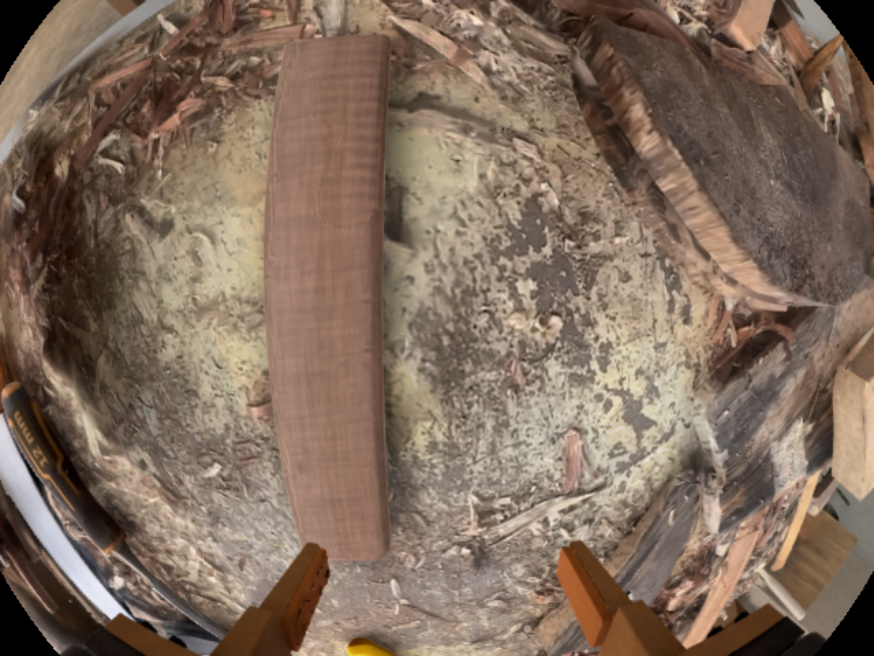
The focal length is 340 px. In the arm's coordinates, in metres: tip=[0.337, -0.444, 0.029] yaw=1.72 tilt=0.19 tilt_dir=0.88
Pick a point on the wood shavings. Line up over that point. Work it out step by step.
Wood shavings: pixel (120, 112)
Where the gripper would land: (423, 456)
Gap right in the image ≈ -0.165 m
Gap up in the image ≈ 0.186 m
Image right, in the arm's axes = (cos(yaw), sin(yaw)) = (cos(1.72), sin(1.72)) = (-0.149, 0.989)
Image up, in the arm's axes = (-sin(yaw), cos(yaw)) = (-0.989, -0.149)
Move = gap right × image right + gap up × image up = -0.165 × (-0.149, 0.989) + 0.186 × (-0.989, -0.149) = (-0.159, -0.191) m
New position = tip + move = (0.337, -0.444) + (-0.159, -0.191) = (0.178, -0.635) m
Distance to move = √((-0.159)² + (-0.191)²) = 0.249 m
Lined up already (within 0.02 m)? 0.249 ≥ 0.02, so no
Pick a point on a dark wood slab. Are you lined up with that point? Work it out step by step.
Dark wood slab: pixel (688, 140)
Where the gripper would land: (423, 456)
Gap right in the image ≈ 0.103 m
Gap up in the image ≈ 0.145 m
Image right, in the arm's axes = (cos(yaw), sin(yaw)) = (cos(1.72), sin(1.72)) = (-0.149, 0.989)
Image up, in the arm's axes = (-sin(yaw), cos(yaw)) = (-0.989, -0.149)
Move = gap right × image right + gap up × image up = 0.103 × (-0.149, 0.989) + 0.145 × (-0.989, -0.149) = (-0.159, 0.080) m
New position = tip + move = (0.337, -0.444) + (-0.159, 0.080) = (0.178, -0.364) m
Distance to move = √((-0.159)² + 0.080²) = 0.178 m
Lined up (within 0.02 m)? 0.178 ≥ 0.02, so no
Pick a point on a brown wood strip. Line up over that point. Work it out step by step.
Brown wood strip: pixel (343, 152)
Where the gripper would land: (423, 456)
Gap right in the image ≈ -0.031 m
Gap up in the image ≈ 0.134 m
Image right, in the arm's axes = (cos(yaw), sin(yaw)) = (cos(1.72), sin(1.72)) = (-0.149, 0.989)
Image up, in the arm's axes = (-sin(yaw), cos(yaw)) = (-0.989, -0.149)
Move = gap right × image right + gap up × image up = -0.031 × (-0.149, 0.989) + 0.134 × (-0.989, -0.149) = (-0.128, -0.051) m
New position = tip + move = (0.337, -0.444) + (-0.128, -0.051) = (0.209, -0.495) m
Distance to move = √((-0.128)² + (-0.051)²) = 0.138 m
Lined up already (within 0.02 m)? 0.138 ≥ 0.02, so no
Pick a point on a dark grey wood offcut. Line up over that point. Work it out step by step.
Dark grey wood offcut: pixel (656, 550)
Where the gripper would land: (423, 456)
Gap right in the image ≈ 0.163 m
Gap up in the image ≈ -0.099 m
Image right, in the arm's axes = (cos(yaw), sin(yaw)) = (cos(1.72), sin(1.72)) = (-0.149, 0.989)
Image up, in the arm's axes = (-sin(yaw), cos(yaw)) = (-0.989, -0.149)
Move = gap right × image right + gap up × image up = 0.163 × (-0.149, 0.989) + (-0.099) × (-0.989, -0.149) = (0.074, 0.176) m
New position = tip + move = (0.337, -0.444) + (0.074, 0.176) = (0.411, -0.268) m
Distance to move = √(0.074² + 0.176²) = 0.191 m
Lined up already (within 0.02 m)? 0.191 ≥ 0.02, so no
